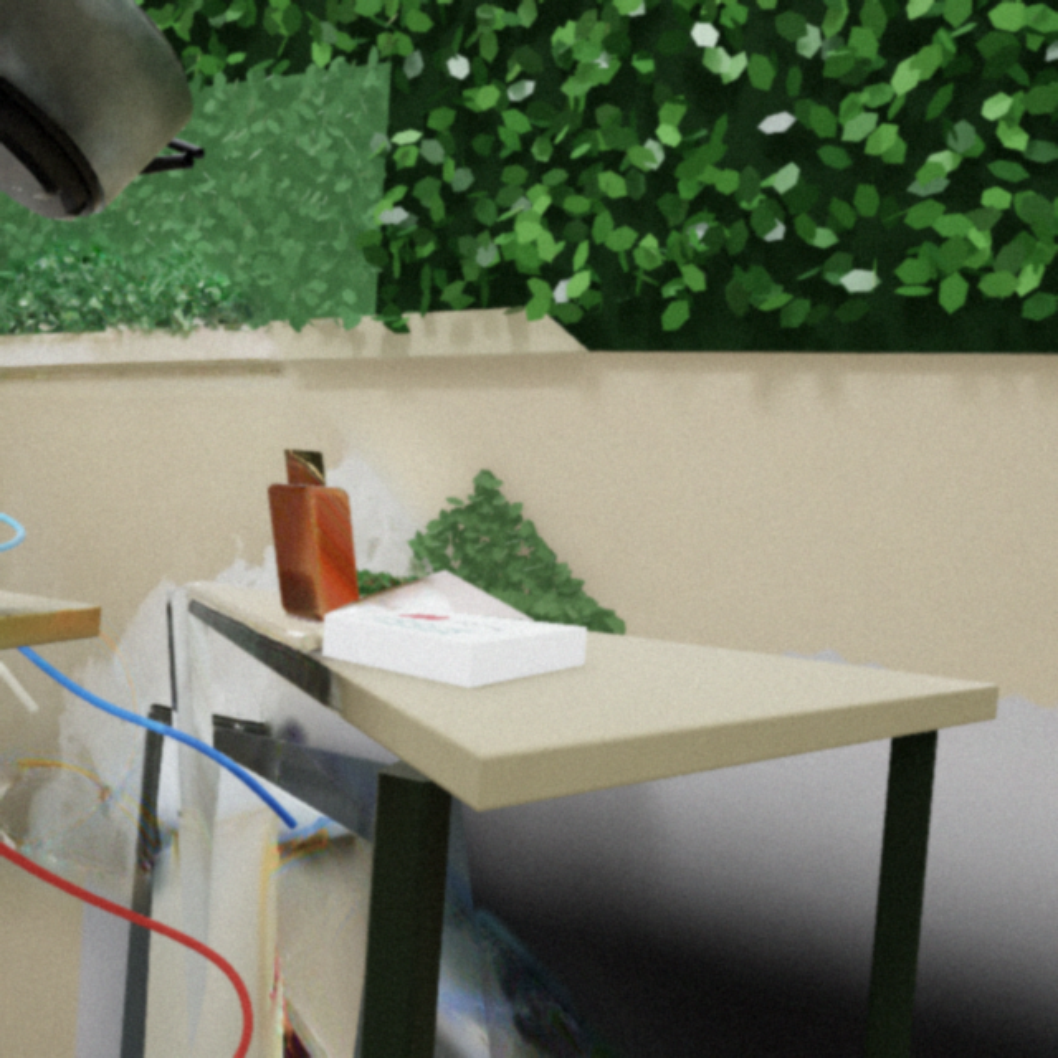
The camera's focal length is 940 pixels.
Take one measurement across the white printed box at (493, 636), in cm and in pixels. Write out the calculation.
Actual size ≈ 12.2 cm
Edges: (347, 605), (585, 657)
Apparent size = √((585 - 347)² + (657 - 605)²) = 244 px
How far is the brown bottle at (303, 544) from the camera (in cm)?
57.6
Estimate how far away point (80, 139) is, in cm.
30.3
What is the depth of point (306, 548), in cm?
54.3
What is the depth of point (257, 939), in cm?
67.9
